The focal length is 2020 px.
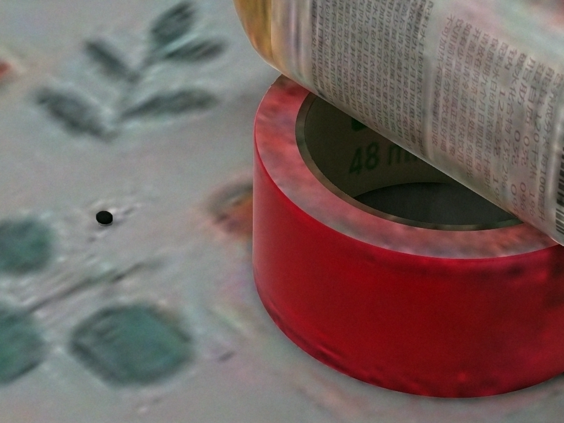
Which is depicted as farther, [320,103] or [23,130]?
[23,130]

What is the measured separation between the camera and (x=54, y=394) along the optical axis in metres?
0.51

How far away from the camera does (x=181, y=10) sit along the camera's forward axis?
63.8 cm

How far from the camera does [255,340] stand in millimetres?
522

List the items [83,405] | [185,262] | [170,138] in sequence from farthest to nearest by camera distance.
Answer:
[170,138]
[185,262]
[83,405]

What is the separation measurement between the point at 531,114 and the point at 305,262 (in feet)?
0.25

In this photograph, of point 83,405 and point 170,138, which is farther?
point 170,138

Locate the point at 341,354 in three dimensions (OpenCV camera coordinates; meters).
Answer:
(0.015, 0.036, 0.510)

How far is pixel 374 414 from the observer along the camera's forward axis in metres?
0.50

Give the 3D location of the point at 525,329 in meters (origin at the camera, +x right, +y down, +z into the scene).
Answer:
(0.060, 0.029, 0.497)

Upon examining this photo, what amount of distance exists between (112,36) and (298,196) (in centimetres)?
15.1

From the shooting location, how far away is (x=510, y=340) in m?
0.50

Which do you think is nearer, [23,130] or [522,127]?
[522,127]

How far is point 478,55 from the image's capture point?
1.512 feet

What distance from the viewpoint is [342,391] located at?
1.669 feet

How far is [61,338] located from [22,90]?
11.0 centimetres

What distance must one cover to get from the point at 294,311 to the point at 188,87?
0.380 feet

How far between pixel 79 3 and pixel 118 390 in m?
0.17

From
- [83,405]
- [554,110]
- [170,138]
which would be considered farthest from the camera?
[170,138]

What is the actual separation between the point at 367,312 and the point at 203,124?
0.12 metres

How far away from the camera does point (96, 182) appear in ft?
1.87

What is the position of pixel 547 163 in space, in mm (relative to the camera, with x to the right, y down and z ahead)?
(60, -11, 459)

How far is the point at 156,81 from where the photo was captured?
60.9cm
